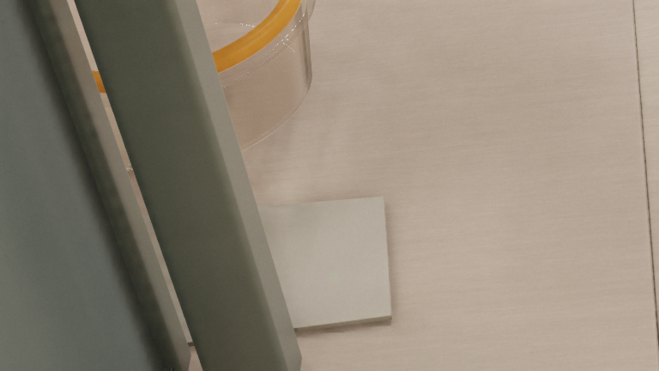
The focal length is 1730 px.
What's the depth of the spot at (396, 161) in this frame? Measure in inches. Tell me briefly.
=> I'd say 35.2 inches.
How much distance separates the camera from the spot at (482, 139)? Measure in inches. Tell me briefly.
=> Looks like 35.2 inches.
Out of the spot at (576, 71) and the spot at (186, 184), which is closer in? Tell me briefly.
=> The spot at (186, 184) is closest.
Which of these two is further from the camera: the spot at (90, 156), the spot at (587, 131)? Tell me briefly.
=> The farther one is the spot at (587, 131).
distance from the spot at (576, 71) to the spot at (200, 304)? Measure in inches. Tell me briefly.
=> My estimate is 11.3 inches.
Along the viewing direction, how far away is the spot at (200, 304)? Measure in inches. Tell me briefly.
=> Approximately 29.0 inches.
